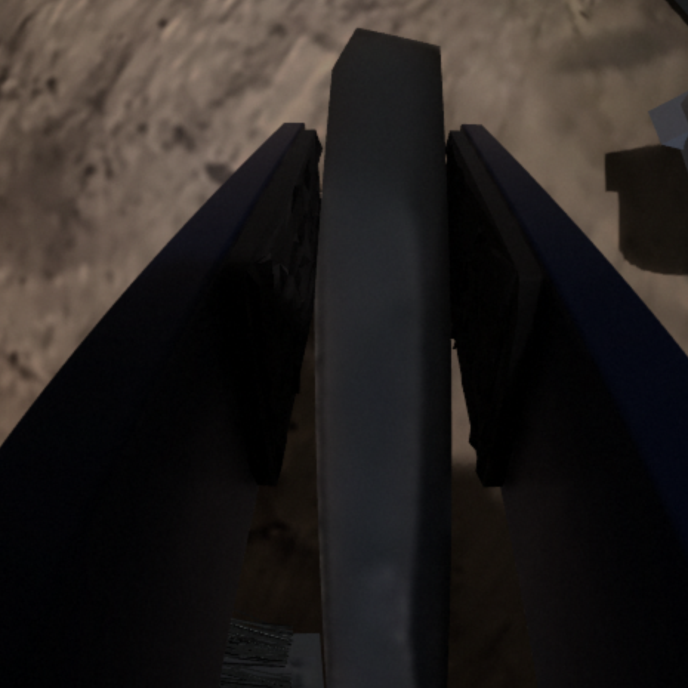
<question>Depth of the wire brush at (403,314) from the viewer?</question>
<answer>about 7.8cm</answer>
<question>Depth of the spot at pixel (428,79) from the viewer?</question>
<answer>about 7.7cm</answer>
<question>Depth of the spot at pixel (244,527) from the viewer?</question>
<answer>about 5.1cm</answer>
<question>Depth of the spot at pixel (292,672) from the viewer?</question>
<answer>about 9.1cm</answer>
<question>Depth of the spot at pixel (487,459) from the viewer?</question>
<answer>about 5.3cm</answer>
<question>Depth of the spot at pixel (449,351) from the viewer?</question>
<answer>about 7.8cm</answer>
